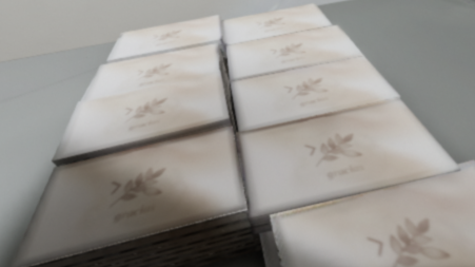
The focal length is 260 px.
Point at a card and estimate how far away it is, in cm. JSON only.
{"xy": [194, 188], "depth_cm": 11.0}
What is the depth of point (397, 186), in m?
0.106
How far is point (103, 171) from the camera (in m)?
0.122
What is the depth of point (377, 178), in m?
0.108
